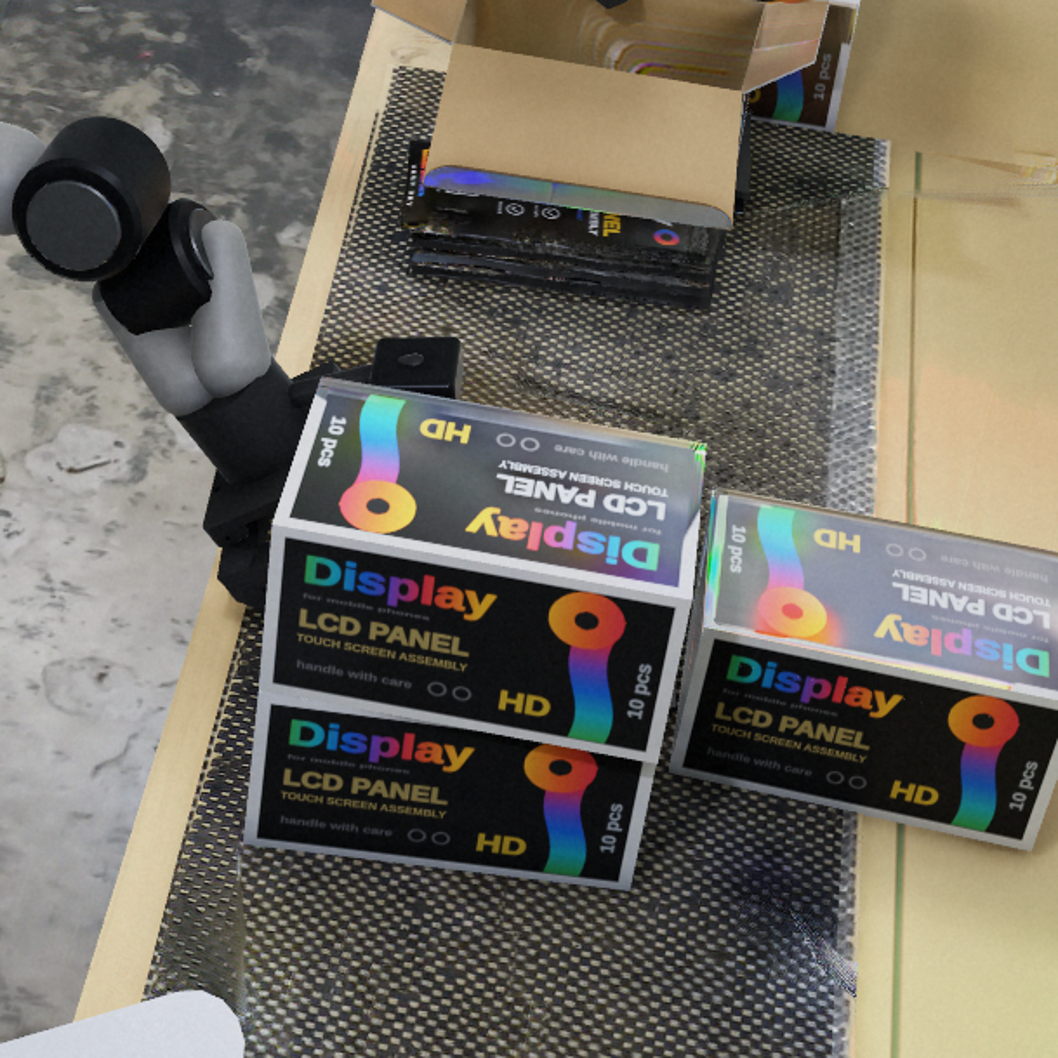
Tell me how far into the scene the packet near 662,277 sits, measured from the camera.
around 5.4 feet
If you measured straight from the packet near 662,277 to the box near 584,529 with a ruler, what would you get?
around 1.5 feet
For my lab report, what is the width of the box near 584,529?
around 0.6 feet
